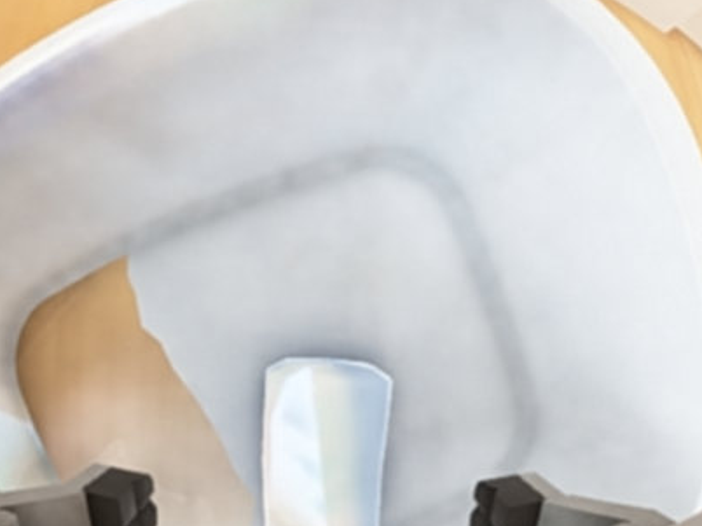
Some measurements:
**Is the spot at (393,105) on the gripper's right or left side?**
Right.

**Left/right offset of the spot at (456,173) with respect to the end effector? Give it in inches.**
2.7 in right.

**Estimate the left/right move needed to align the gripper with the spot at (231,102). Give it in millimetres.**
28 mm left.

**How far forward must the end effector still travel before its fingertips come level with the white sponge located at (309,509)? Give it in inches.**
2.6 in.

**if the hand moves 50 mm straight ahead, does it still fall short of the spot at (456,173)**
Yes.

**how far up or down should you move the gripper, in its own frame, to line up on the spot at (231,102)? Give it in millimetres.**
115 mm up.

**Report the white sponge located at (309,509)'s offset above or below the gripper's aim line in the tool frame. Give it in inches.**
1.5 in down.

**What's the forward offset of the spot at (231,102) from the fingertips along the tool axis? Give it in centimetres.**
3.3 cm.

